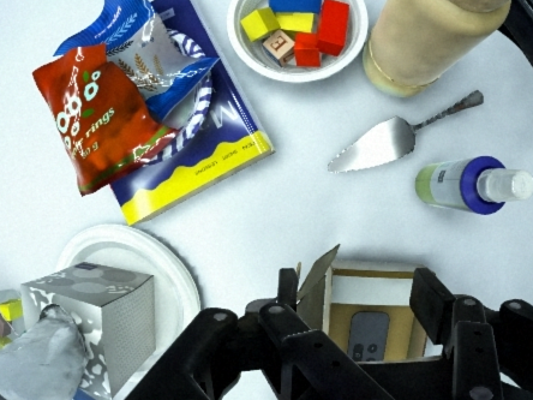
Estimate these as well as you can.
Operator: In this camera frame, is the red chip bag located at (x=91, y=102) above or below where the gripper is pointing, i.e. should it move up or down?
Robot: up
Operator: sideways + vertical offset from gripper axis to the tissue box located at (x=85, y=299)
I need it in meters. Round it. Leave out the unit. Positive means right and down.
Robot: [-0.23, +0.09]
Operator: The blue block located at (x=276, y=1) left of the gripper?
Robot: Yep
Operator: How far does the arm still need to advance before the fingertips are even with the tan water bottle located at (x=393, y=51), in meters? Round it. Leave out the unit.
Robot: 0.16
